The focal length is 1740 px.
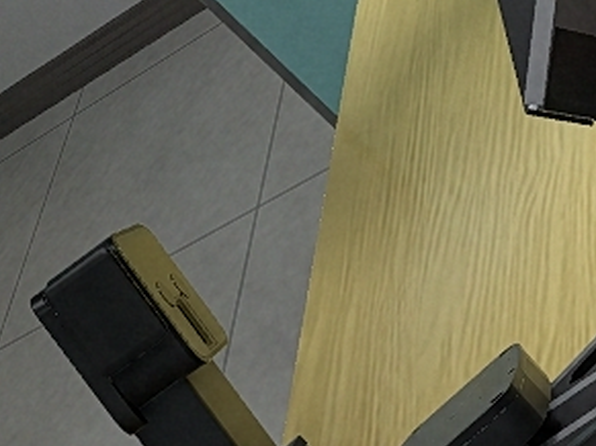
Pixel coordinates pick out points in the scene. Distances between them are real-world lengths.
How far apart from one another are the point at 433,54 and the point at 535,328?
0.253m

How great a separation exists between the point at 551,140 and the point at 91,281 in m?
0.408

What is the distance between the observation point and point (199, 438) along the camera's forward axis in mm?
459

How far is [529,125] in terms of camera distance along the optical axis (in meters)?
0.839

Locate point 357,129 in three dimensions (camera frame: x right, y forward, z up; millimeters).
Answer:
(33, 956, 51)

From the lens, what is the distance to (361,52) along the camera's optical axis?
3.314 feet

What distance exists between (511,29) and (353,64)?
0.586 meters

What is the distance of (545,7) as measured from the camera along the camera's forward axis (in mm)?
415

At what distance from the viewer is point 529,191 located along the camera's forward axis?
2.641 ft

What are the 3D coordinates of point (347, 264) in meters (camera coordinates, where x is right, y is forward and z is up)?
(0.025, 0.876, -0.021)

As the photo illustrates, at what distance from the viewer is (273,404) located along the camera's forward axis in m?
2.261

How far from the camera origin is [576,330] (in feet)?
2.359

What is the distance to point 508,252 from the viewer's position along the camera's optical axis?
78.6 cm

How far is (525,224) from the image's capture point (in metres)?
0.791

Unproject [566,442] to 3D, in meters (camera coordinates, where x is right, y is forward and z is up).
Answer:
(0.066, 0.425, -0.054)
